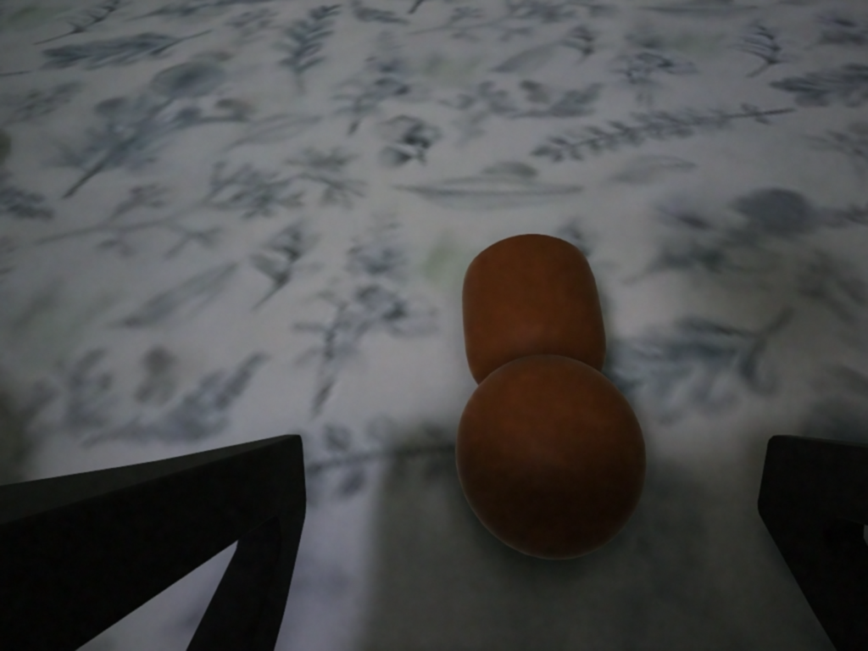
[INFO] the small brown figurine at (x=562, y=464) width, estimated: 28 mm
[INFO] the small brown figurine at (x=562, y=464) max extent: 66 mm
